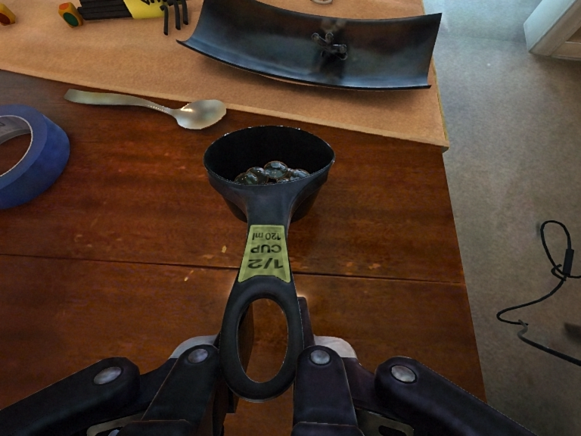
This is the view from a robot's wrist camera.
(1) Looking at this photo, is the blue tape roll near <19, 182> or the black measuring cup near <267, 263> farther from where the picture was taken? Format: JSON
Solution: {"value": "blue tape roll"}
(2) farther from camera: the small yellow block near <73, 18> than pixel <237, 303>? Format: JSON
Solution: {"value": true}
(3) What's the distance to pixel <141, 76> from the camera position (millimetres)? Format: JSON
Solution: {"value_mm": 285}
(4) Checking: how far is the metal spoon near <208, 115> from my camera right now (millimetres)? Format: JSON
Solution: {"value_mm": 256}
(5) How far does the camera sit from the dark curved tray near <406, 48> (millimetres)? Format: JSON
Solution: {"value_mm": 245}
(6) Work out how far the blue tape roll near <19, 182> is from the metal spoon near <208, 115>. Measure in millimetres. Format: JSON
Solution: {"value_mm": 183}
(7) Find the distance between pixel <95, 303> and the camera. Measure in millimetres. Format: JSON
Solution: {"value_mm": 198}
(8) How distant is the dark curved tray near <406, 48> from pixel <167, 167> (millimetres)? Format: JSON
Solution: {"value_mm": 276}
